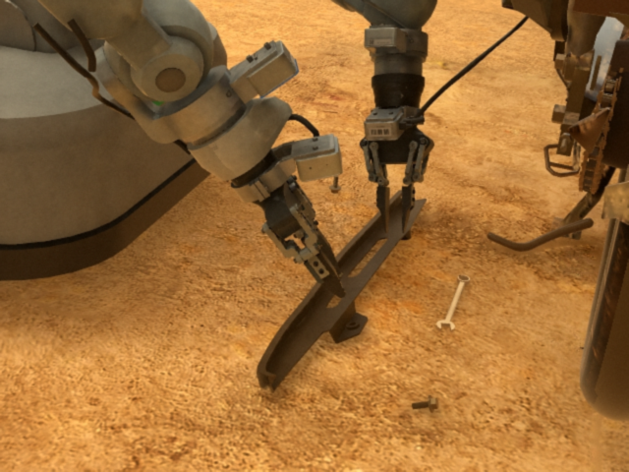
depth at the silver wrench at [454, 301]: 1.232 m
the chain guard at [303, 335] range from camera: 1.116 m
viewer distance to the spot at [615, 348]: 0.716 m
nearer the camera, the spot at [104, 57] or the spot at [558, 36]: the spot at [104, 57]
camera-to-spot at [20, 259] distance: 1.083 m
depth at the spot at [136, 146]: 1.162 m
